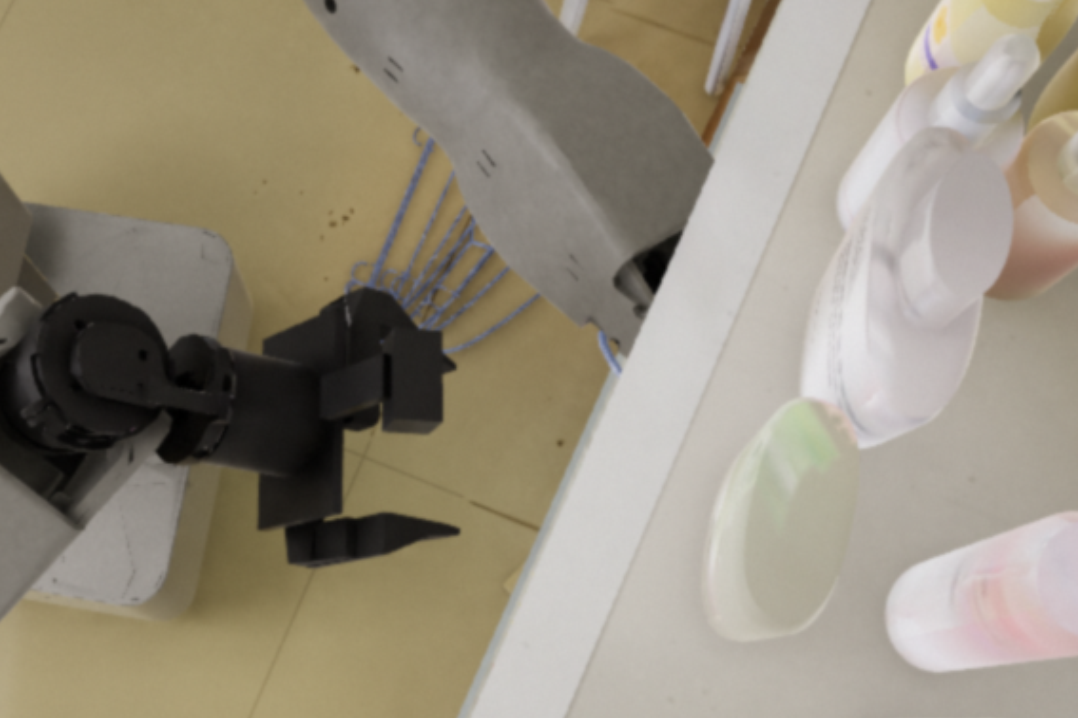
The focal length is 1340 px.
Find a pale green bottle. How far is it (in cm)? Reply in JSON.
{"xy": [750, 585], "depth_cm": 40.8}
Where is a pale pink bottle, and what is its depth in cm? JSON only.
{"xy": [999, 591], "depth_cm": 37.4}
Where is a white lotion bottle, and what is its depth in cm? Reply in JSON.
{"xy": [945, 238], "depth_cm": 36.2}
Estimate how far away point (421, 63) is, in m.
0.717
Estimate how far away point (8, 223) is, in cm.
125.3
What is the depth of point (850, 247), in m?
0.431
